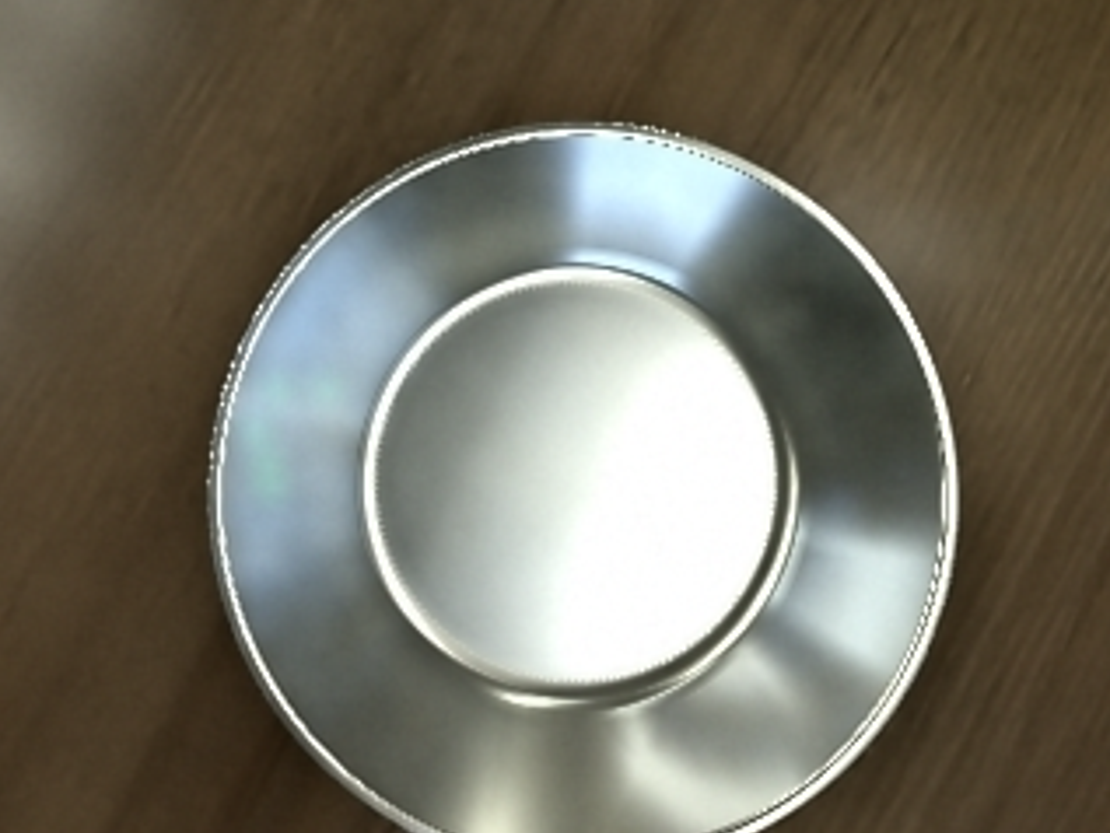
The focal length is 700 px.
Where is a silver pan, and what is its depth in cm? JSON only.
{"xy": [625, 355], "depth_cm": 15.2}
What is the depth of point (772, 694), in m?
0.137
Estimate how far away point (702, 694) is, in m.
0.143
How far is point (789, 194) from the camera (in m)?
0.130
